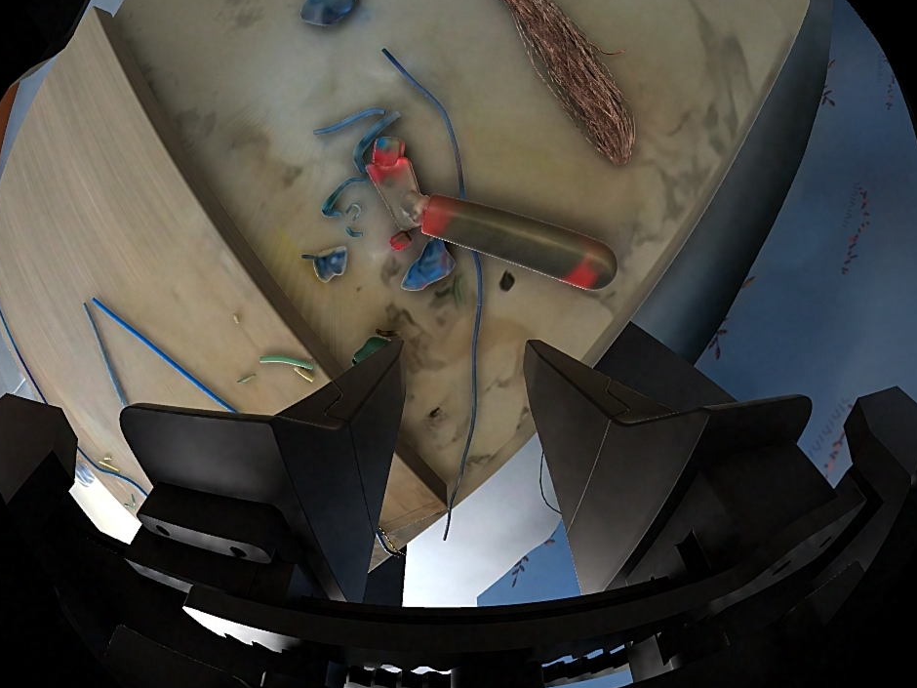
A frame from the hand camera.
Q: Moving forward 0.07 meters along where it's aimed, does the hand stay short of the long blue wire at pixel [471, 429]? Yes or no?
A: yes
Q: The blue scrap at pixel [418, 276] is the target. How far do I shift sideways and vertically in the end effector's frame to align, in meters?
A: 0.022 to the left, 0.014 down
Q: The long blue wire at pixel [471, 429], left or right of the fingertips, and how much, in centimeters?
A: 1.7 to the right
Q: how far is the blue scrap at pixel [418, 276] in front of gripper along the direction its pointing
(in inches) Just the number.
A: 5.0
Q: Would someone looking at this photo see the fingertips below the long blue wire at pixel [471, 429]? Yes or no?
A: no
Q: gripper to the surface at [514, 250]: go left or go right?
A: right
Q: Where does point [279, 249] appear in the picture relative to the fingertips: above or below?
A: above
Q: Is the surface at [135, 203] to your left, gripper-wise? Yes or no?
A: yes
